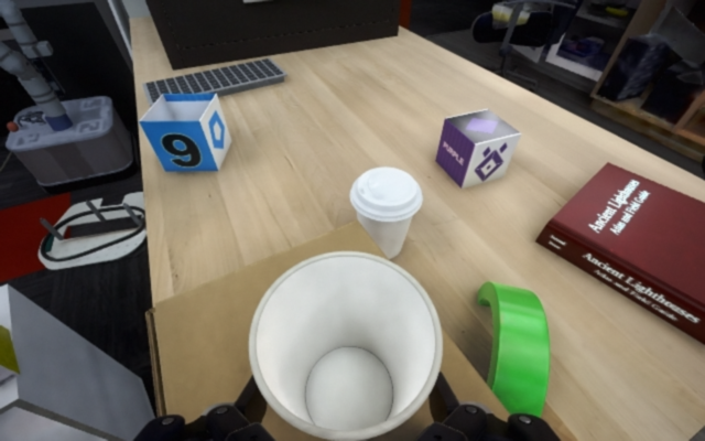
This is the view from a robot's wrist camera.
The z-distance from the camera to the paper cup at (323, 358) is 23.9 centimetres.
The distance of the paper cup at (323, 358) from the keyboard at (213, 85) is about 69.2 centimetres.
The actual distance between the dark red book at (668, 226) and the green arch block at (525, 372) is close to 31.1 centimetres.
